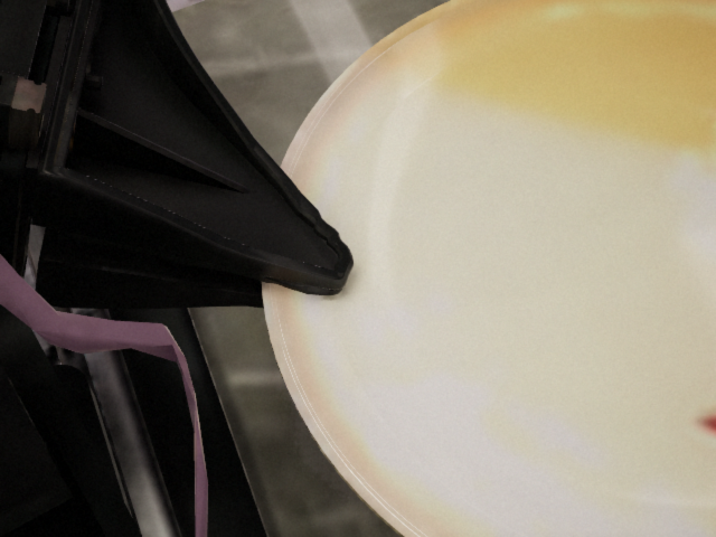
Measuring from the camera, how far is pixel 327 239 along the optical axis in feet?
1.312

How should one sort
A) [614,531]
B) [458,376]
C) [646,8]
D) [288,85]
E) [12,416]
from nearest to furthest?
1. [12,416]
2. [614,531]
3. [458,376]
4. [646,8]
5. [288,85]

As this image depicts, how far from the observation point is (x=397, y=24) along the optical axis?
22.57 inches

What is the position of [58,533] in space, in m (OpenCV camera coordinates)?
(-0.069, 0.061, 0.364)

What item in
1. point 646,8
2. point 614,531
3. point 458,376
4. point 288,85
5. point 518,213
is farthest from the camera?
point 288,85

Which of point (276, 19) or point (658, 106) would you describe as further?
point (276, 19)

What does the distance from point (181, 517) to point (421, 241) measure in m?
0.128

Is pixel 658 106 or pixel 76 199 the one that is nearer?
pixel 76 199

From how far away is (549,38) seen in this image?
44.9 centimetres

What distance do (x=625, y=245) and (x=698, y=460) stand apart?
64 mm

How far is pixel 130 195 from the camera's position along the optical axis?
37.3cm

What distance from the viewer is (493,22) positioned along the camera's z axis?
44.9cm

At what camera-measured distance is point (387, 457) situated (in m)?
0.369

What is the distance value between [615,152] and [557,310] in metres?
0.055

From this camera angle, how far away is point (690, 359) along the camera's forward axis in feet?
1.285

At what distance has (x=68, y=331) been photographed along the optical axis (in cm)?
30.0

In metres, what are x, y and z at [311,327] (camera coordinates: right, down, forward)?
(-0.011, 0.015, 0.389)

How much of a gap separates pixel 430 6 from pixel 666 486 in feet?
0.843

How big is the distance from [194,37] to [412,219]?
0.197m

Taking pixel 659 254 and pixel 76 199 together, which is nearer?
pixel 76 199

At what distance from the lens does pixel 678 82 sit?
0.443 meters

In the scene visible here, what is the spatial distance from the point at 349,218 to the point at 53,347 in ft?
0.454

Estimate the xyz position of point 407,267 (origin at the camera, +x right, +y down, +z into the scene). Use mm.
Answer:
(13, 0, 406)
